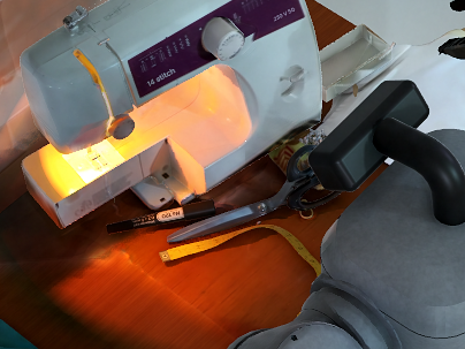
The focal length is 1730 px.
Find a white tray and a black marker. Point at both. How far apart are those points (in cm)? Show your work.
White tray: pixel (364, 58), depth ≈ 232.4 cm
Black marker: pixel (173, 217), depth ≈ 220.8 cm
Gap across the image ≈ 32.6 cm
Depth gap = 232.4 - 220.8 = 11.6 cm
Straight-line distance = √(gap across the image² + depth gap²) = √(32.6² + 11.6²) = 34.6 cm
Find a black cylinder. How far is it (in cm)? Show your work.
Position in the image: (124, 226)
Edge pixels: (107, 229), (132, 224)
Size in the image = √((132 - 107)² + (229 - 224)²) = 25 px
Actual size ≈ 3.3 cm
Depth = focal length · actual size / size in the image = 1730 · 3.3 / 25 = 228.4 cm
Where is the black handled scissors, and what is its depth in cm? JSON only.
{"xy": [303, 176], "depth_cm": 222.1}
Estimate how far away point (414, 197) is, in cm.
158.7
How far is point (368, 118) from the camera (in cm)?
156.9
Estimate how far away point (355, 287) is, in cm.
156.1
